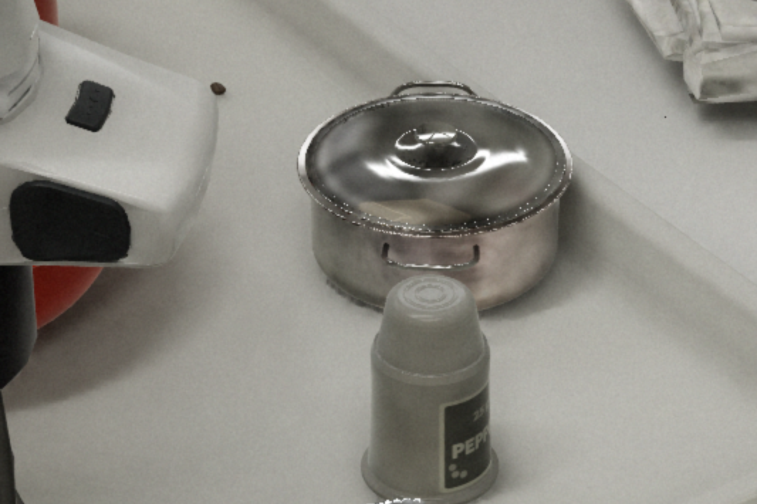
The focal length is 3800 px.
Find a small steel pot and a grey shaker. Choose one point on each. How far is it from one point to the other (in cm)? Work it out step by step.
Small steel pot: at (387, 263), depth ≈ 131.6 cm
Grey shaker: at (416, 341), depth ≈ 122.6 cm
Gap in the image plane ≈ 3.2 cm
Depth gap = 131.6 - 122.6 = 9.0 cm
Distance = √(gap in the image plane² + depth gap²) = √(3.2² + 9.0²) = 9.6 cm
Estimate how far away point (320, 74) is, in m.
1.487
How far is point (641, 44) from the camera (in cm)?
152.2
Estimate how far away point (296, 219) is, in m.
1.401
